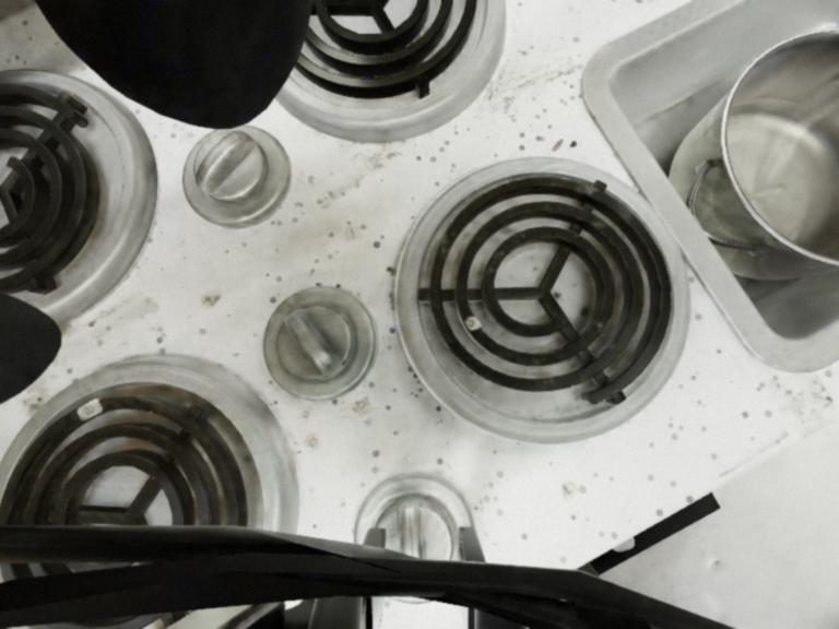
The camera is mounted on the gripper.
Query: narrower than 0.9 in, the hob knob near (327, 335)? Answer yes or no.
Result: no
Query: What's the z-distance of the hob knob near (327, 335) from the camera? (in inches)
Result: Around 6.6 in.
